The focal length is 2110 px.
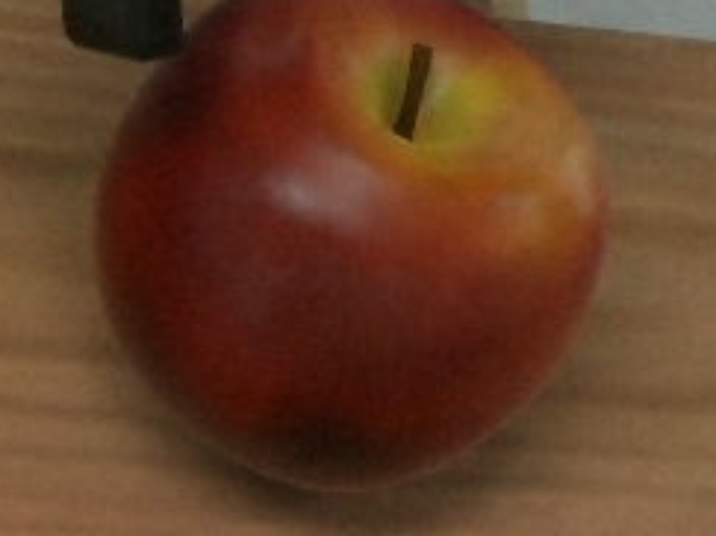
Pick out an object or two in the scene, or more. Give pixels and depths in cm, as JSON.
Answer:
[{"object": "red apple", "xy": [290, 287], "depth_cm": 30.5}]

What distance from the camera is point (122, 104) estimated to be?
0.399 m

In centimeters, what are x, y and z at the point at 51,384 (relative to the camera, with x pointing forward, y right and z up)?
(36.2, -5.3, -2.0)

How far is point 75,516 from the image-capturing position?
13.77 inches

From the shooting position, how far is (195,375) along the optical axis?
12.62 inches

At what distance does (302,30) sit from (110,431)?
8.3 cm

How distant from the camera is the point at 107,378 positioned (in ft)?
1.200

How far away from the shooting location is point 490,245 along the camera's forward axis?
311 mm

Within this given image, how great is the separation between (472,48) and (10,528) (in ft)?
0.356

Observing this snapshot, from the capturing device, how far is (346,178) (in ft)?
1.005

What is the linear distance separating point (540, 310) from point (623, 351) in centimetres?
8.0

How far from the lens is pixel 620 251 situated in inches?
16.11

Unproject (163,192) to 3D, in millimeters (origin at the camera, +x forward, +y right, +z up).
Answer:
(316, -29, 11)

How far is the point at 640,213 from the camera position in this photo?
41.6cm
